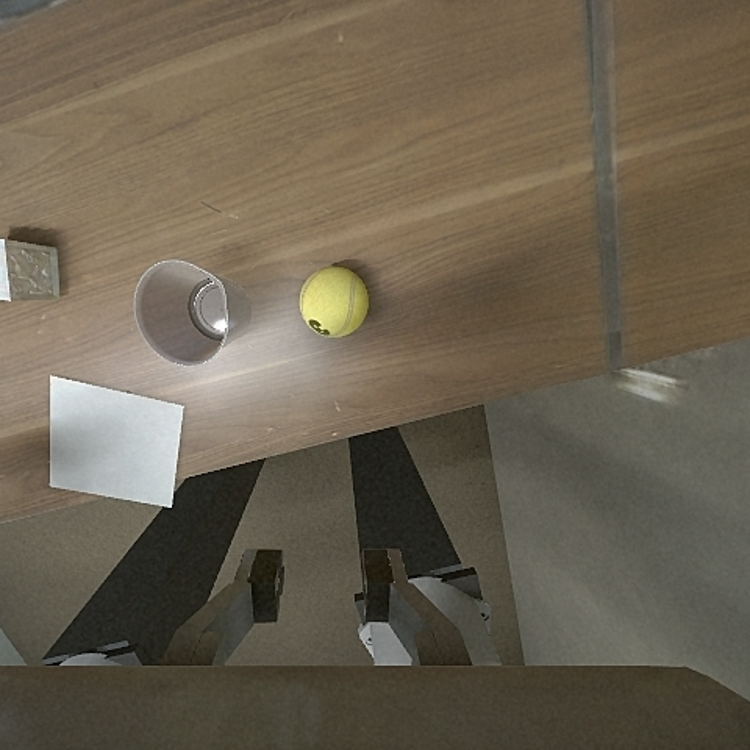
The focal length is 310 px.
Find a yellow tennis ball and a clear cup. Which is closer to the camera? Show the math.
Yellow tennis ball: at (335, 305), depth ~ 27.2 cm
Clear cup: at (208, 310), depth ~ 33.4 cm
Comparison: 27.2 < 33.4
Closer to the camera: yellow tennis ball
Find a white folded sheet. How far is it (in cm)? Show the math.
Location: (100, 422)
Edge pixels: (50, 431), (177, 453)
Size in the image = sqrt((177 - 50)**2 + (453 - 431)**2) = 129 px
True size ~ 15.0 cm
Distance from the camera = focal length * true size / size in the image = 310 * 15.0 / 129 = 36.0 cm
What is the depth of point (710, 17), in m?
0.276
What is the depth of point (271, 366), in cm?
35.4
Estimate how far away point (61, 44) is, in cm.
27.8
